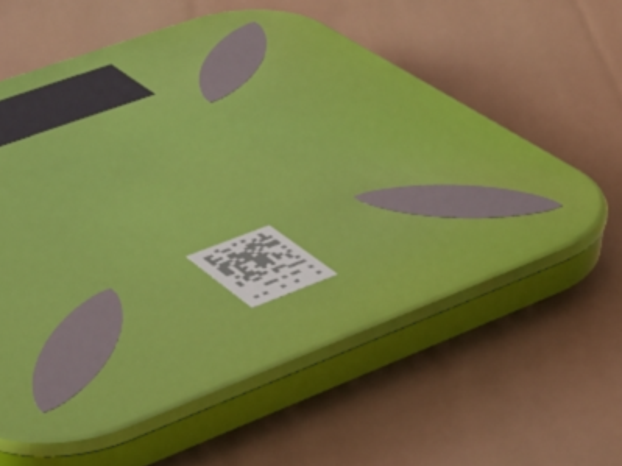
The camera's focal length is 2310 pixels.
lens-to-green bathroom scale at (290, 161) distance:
86.3 centimeters
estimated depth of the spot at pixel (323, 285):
78.3 centimeters
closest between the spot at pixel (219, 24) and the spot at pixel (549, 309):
the spot at pixel (549, 309)
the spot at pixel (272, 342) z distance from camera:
75.4 centimeters
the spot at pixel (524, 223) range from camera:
81.1 centimeters
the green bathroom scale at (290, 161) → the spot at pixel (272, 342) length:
12.6 centimeters
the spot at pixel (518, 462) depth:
73.1 centimeters
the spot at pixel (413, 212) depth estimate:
82.2 centimeters
